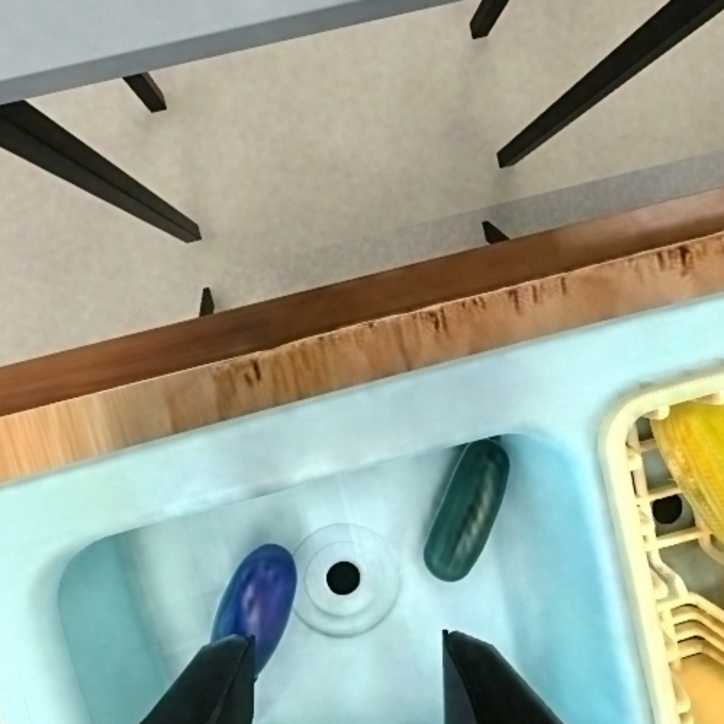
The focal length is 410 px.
deeper object, the surface at (511,362) vs the dark green cucumber at (473,505) = dark green cucumber at (473,505)
real distance the dark green cucumber at (473,505) to the surface at (657,627) (cm) = 7
viewer distance to the surface at (476,451) (cm) = 20
the surface at (420,694) distance to camera (cm) = 23
